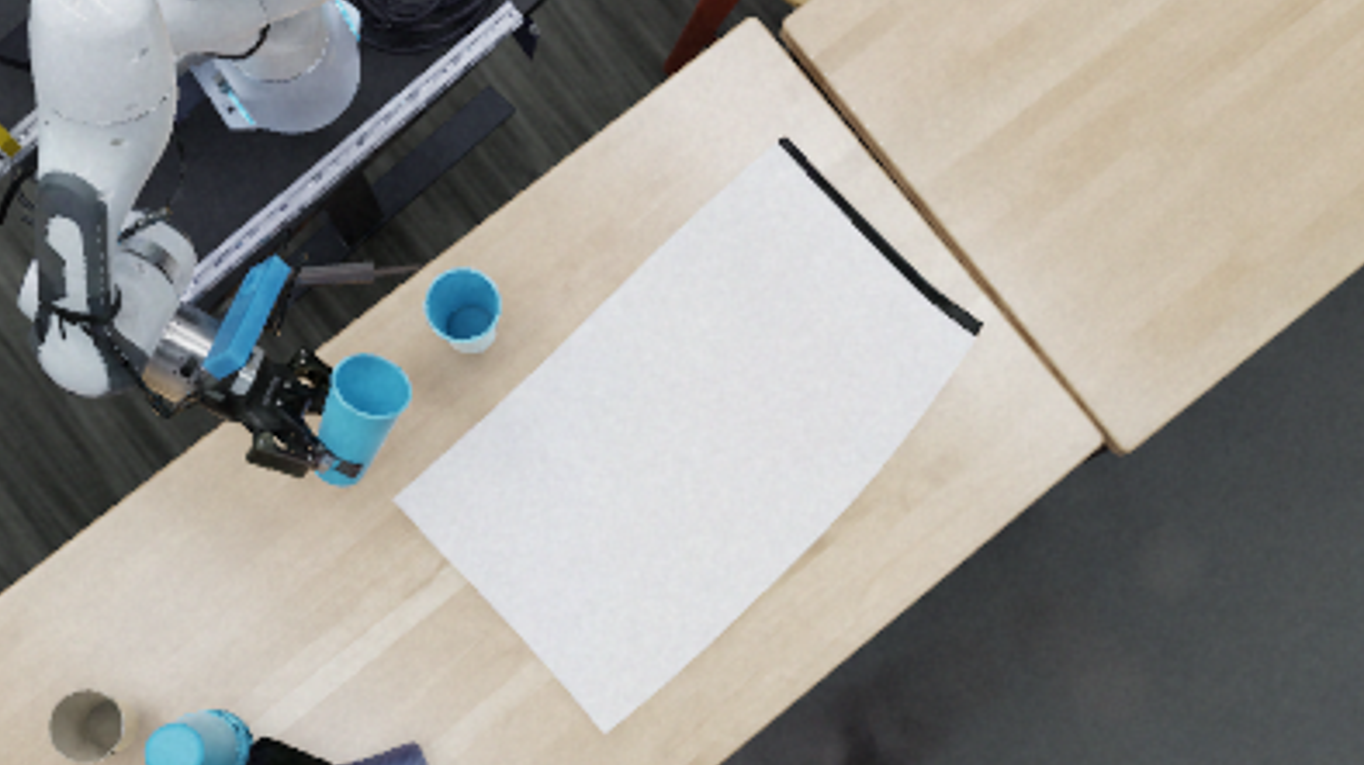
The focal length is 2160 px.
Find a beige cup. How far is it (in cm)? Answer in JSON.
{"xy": [95, 721], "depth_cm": 219.8}
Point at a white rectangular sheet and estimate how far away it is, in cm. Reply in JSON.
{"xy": [555, 486], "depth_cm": 226.9}
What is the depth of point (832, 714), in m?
3.275
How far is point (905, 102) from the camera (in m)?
2.358
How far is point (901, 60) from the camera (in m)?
2.364
